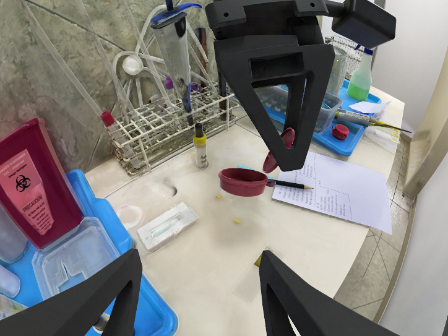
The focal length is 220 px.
<question>If we only count the gripper's forward direction, how far is the cream test tube rack at (x=118, y=149) from the fingertips?
[A] 1662 mm
[B] 470 mm
[C] 250 mm
[D] 884 mm</question>
<answer>C</answer>
<question>Looking down from my wrist, is the white tubing at (x=132, y=62) off to my left?
[A] No
[B] Yes</question>
<answer>B</answer>
<question>alignment move for the dark red round container at (x=229, y=184) in mm?</question>
<answer>18 mm to the right, 6 mm up.</answer>
<question>In the gripper's frame, what is the left/right and up/down move toward the long glass pipette at (x=155, y=76)?
[A] 81 mm to the right, 88 mm down
[B] 81 mm to the left, 88 mm up
[C] 81 mm to the right, 88 mm up
[D] 81 mm to the left, 88 mm down</question>
<answer>B</answer>
